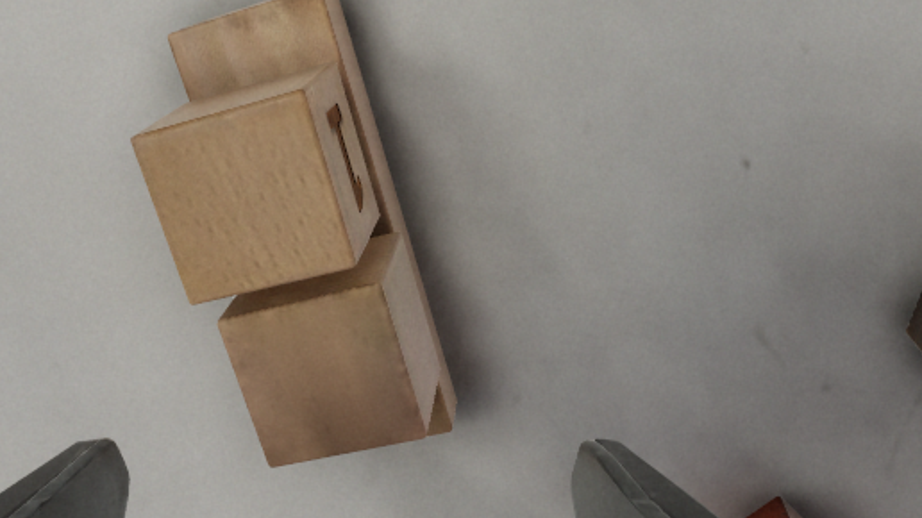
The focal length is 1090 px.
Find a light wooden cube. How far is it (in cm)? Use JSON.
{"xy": [258, 184], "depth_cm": 17.5}
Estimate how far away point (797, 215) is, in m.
0.208
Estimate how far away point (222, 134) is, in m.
0.173
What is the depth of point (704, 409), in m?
0.227
